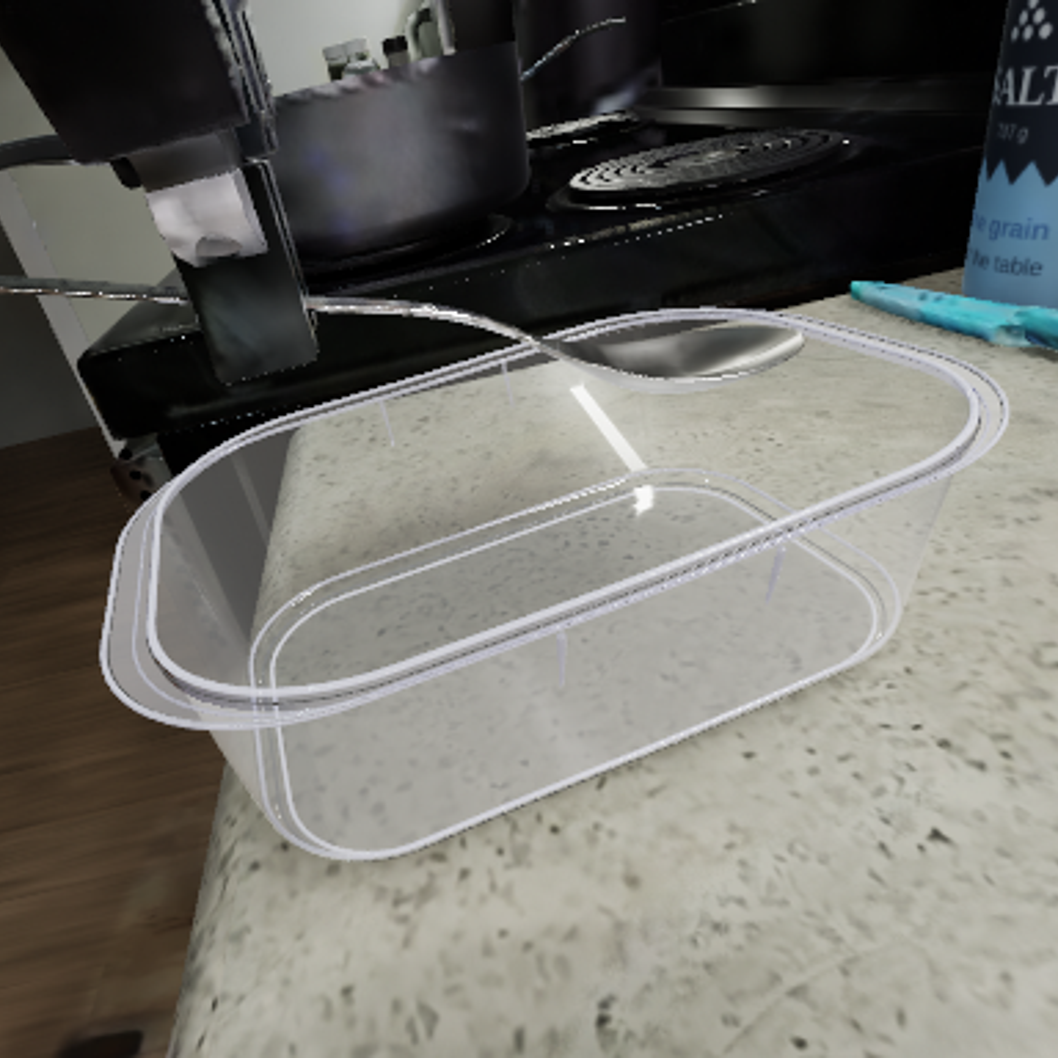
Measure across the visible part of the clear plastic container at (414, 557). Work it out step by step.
Physical size: about 18.0 cm
Opposite edges: (148, 717), (980, 371)
Size in the image = sqrt((980 - 148)^2 + (717 - 371)^2) = 901 px
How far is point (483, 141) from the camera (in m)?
0.399
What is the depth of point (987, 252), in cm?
33.0
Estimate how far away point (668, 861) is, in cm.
14.3
